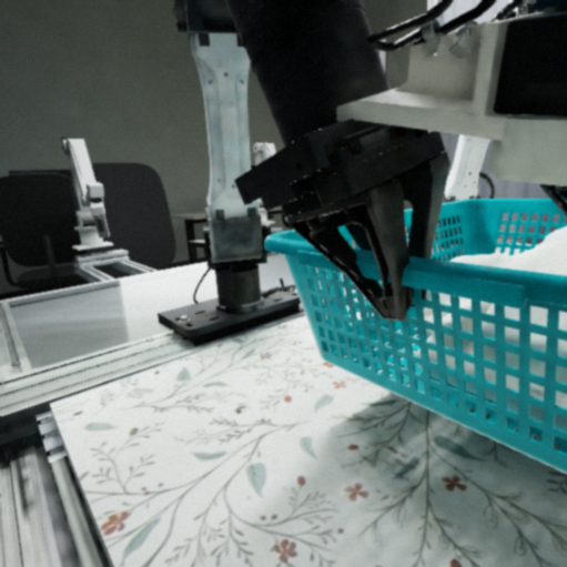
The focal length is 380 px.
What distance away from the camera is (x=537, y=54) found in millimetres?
107

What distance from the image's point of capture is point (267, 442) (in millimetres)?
292

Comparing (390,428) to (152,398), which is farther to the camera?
(152,398)

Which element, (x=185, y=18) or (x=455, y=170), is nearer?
(x=185, y=18)

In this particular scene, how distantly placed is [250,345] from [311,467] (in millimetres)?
225

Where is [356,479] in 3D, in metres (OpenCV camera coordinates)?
(0.048, 0.129, 0.250)

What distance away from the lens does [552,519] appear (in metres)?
0.213

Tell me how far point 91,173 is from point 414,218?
1.064 m

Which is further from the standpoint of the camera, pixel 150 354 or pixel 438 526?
pixel 150 354

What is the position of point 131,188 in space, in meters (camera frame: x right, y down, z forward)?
(-0.773, -0.483, 1.933)

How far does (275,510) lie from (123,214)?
1.913 meters

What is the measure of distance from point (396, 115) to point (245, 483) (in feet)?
0.768

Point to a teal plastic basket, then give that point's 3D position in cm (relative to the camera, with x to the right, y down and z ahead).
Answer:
(504, 290), at (8.8, 0.3, 15.1)

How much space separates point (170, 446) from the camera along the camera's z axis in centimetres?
29.3

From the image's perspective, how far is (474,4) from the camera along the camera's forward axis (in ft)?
3.437

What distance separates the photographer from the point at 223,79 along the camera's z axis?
40.8 centimetres

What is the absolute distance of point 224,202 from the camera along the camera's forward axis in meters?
0.464

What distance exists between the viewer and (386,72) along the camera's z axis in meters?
1.332
